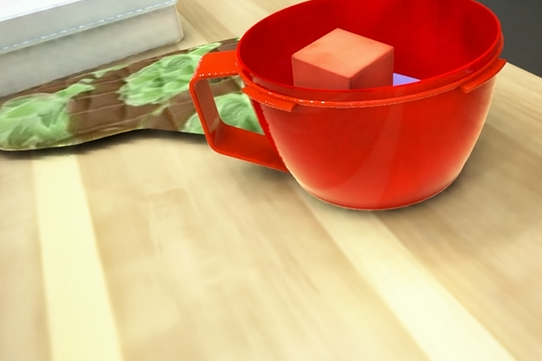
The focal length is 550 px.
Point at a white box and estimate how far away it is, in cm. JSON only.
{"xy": [27, 3], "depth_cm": 46.4}
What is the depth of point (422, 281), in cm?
24.6
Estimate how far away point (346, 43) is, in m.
0.273
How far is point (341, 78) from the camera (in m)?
0.251
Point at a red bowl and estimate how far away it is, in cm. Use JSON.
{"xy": [343, 139], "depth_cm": 24.6}
